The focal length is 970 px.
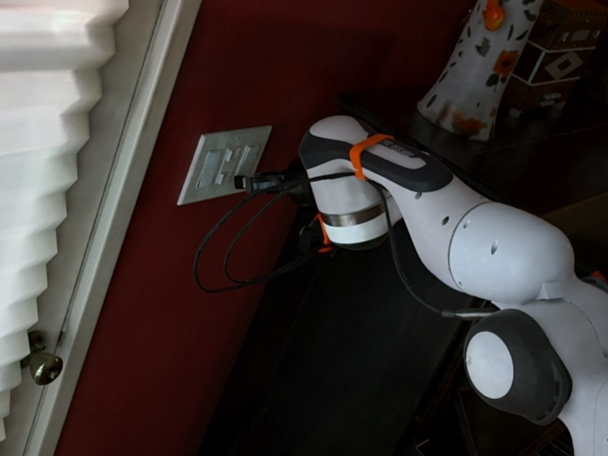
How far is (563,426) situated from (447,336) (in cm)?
60.1

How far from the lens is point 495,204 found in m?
1.087

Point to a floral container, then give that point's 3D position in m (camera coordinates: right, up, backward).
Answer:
(469, 89), at (0.279, 0.233, -1.635)

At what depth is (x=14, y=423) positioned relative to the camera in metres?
1.474

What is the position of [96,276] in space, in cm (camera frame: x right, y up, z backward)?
(-30.0, -7.0, -139.5)

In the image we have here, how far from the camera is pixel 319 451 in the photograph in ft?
5.850

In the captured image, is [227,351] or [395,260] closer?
[395,260]

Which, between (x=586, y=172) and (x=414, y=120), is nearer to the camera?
(x=414, y=120)

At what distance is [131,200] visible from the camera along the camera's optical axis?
4.452 ft

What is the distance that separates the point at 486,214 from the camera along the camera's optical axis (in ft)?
3.493

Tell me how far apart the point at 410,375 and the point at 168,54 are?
2.325 ft

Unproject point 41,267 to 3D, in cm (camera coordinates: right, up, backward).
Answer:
(-35.5, -5.4, -130.5)

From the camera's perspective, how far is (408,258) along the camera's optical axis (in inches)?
63.16

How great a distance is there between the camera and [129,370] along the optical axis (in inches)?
65.21

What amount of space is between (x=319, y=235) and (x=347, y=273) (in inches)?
10.89

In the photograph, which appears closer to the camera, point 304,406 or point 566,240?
point 566,240

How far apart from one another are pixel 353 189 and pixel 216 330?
0.658m

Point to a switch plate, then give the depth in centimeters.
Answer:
(192, 180), 147.0 centimeters

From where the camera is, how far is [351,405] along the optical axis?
1722 mm
